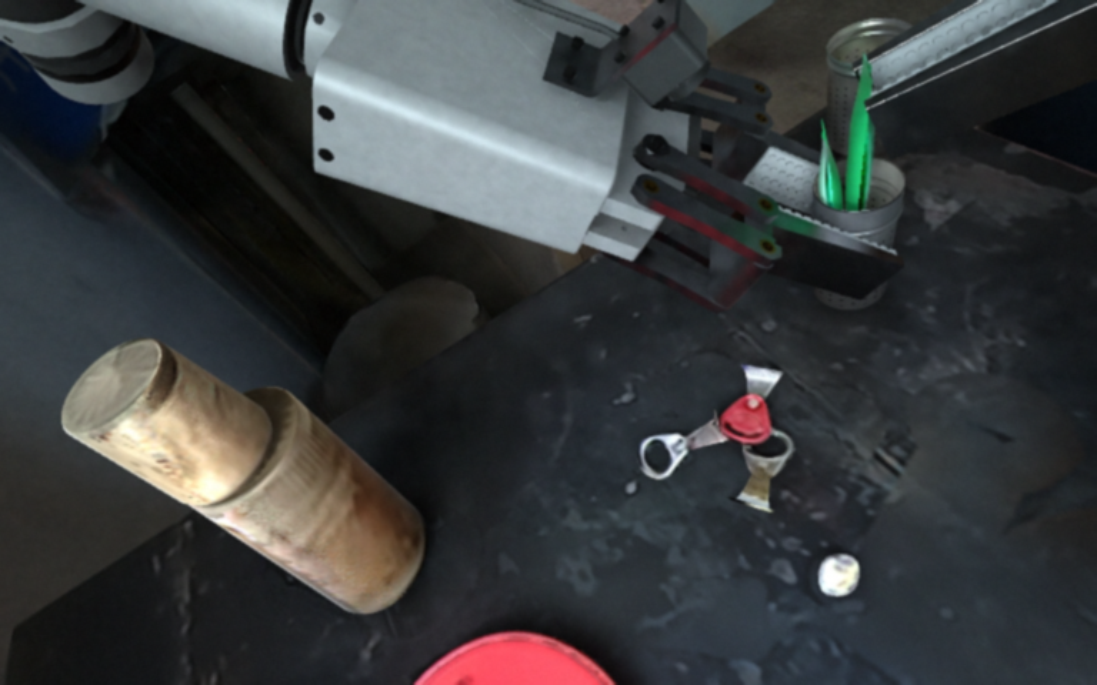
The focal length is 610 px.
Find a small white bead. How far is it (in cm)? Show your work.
Pixel: (834, 574)
Edge pixels: (839, 553), (839, 596)
Size in the image = 596 - 553 = 43 px
Actual size ≈ 1.4 cm
Distance from the camera = focal length × actual size / size in the image = 610 × 1.4 / 43 = 19.9 cm
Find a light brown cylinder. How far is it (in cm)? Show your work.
Pixel: (219, 448)
Edge pixels: (137, 475), (201, 368)
Size in the image = √((201 - 137)² + (475 - 368)²) = 125 px
Actual size ≈ 3.3 cm
Distance from the camera = focal length × actual size / size in the image = 610 × 3.3 / 125 = 16.1 cm
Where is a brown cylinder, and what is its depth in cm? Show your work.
Pixel: (329, 521)
Edge pixels: (277, 564), (353, 451)
Size in the image = √((353 - 277)² + (564 - 451)²) = 136 px
Actual size ≈ 4.6 cm
Distance from the camera = focal length × actual size / size in the image = 610 × 4.6 / 136 = 20.6 cm
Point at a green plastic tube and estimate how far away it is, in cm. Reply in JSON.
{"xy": [857, 141], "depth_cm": 21.0}
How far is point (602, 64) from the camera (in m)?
0.208
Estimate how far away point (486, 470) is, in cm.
27.7
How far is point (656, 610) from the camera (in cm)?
21.9
